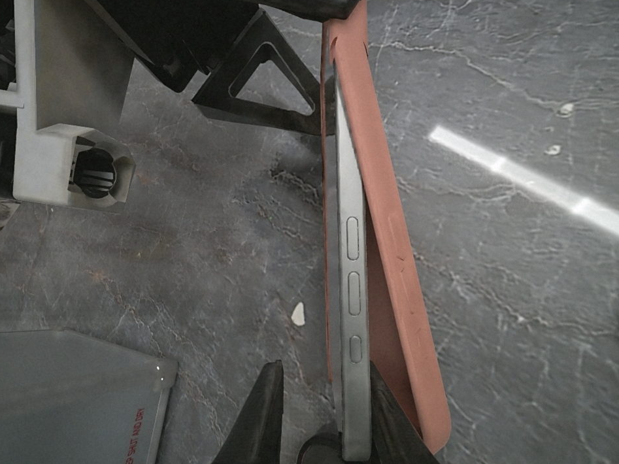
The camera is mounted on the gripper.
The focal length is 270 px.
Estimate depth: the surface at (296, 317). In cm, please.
15.9 cm
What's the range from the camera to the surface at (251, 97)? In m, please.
0.223 m
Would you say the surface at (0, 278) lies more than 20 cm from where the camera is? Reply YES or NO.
YES
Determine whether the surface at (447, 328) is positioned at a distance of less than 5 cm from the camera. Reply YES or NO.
NO
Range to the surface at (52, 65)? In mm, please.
96 mm
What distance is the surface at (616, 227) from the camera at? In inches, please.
4.3 in
